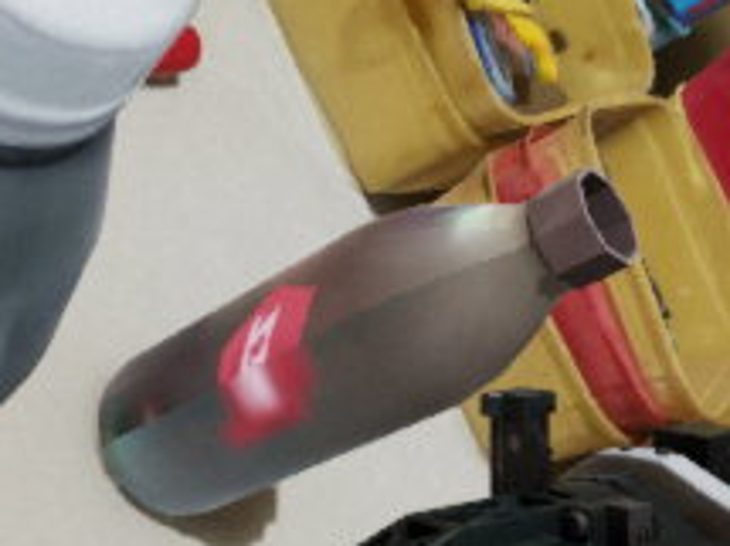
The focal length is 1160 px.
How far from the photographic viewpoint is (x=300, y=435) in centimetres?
36.3

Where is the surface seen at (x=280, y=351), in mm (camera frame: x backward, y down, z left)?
(-354, 24, 26)

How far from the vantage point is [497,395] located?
0.269 metres

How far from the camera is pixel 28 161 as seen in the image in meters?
0.143

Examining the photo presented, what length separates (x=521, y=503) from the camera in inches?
10.29

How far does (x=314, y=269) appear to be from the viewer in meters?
0.355

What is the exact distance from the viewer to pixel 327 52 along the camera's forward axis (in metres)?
0.607

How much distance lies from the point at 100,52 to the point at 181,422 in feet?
0.869

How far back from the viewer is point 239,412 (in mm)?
367

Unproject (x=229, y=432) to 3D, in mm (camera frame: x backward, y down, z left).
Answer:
(-372, 52, 44)

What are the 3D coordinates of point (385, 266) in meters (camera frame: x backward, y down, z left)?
(-0.335, -0.002, -0.005)

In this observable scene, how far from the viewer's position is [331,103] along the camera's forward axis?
610 mm

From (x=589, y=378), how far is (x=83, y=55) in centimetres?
46.1

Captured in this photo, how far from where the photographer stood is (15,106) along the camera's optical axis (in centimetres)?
13.1
